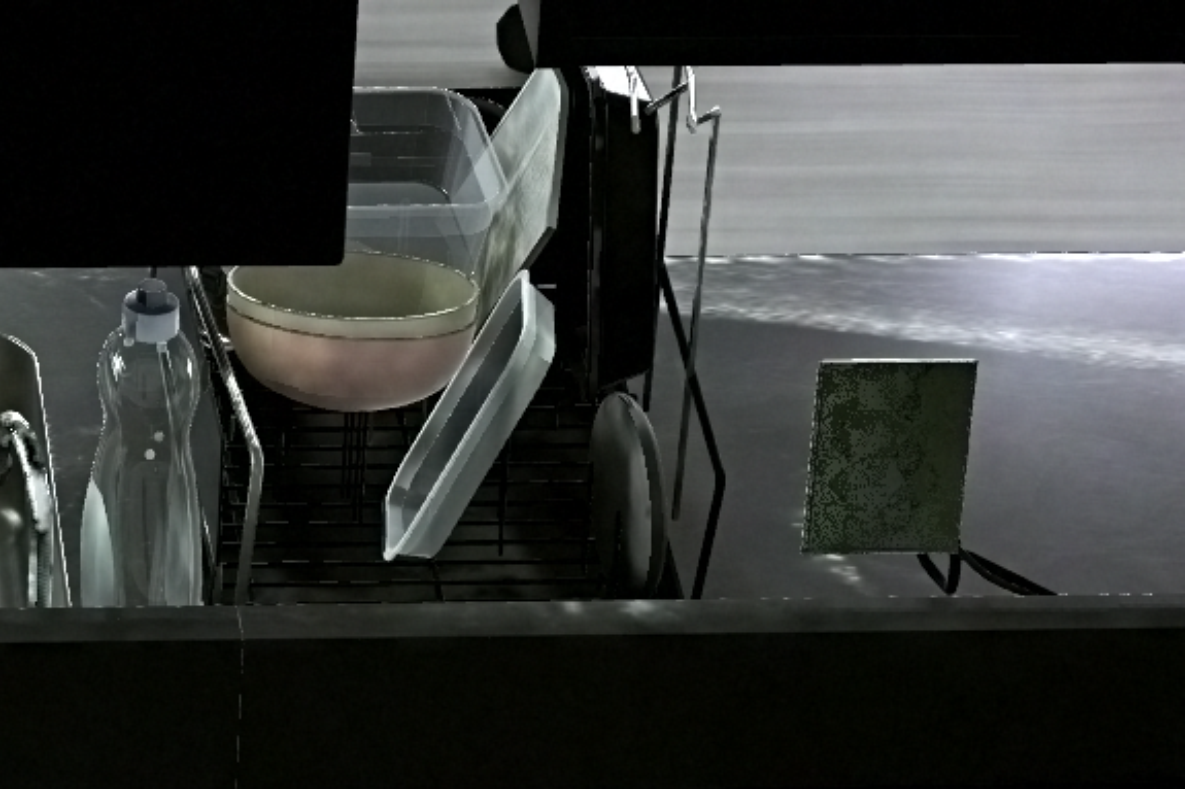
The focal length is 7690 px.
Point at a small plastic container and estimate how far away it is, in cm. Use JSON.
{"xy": [516, 324], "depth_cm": 449.4}
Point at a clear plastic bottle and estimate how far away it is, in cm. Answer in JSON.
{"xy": [139, 460], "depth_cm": 432.2}
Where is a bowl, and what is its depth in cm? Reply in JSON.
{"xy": [448, 293], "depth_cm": 454.7}
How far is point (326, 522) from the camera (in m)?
4.59
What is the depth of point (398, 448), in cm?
461.1
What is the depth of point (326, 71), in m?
4.13
